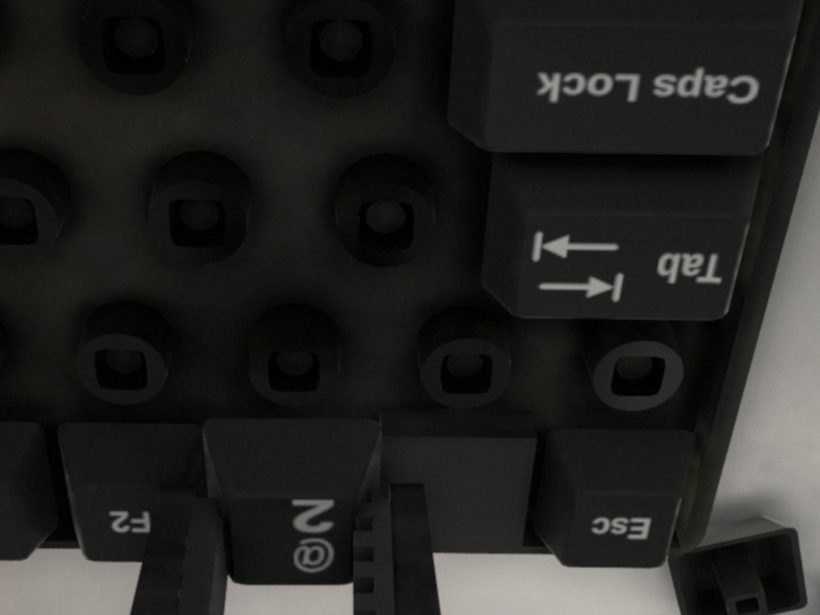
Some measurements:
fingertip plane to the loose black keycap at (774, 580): 3.3 cm
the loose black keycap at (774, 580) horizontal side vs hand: right
